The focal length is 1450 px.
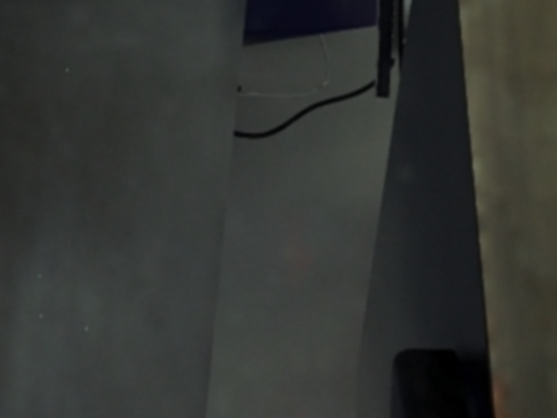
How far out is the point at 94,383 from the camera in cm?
41.5

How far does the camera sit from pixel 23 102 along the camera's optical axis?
312 millimetres

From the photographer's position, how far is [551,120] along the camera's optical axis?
0.523ft

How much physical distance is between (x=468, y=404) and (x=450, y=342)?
19 mm

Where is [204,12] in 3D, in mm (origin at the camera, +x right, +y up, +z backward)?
(-33, 88, -648)

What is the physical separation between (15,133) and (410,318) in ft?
0.402

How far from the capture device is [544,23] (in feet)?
0.545

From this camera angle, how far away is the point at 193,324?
0.662m

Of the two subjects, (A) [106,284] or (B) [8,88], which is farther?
(A) [106,284]

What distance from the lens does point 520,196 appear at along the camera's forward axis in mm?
154

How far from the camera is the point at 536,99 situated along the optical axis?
161 mm

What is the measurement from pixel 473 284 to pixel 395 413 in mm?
20

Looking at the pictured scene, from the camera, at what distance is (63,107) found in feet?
1.164

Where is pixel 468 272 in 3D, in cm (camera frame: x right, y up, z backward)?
(2.1, -0.7, -15.7)

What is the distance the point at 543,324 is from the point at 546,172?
0.019 m

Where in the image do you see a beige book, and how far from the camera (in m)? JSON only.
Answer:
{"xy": [527, 39], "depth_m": 0.165}
